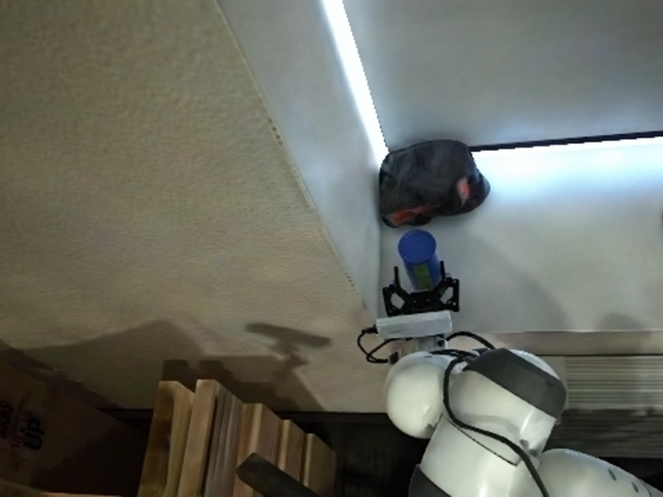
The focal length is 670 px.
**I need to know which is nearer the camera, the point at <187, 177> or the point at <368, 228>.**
the point at <187, 177>

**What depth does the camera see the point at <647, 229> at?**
1.39m or so.

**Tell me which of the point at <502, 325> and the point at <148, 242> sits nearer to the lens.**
It looks like the point at <148, 242> is nearer.

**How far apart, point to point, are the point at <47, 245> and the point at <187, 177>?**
Estimated: 0.40m.

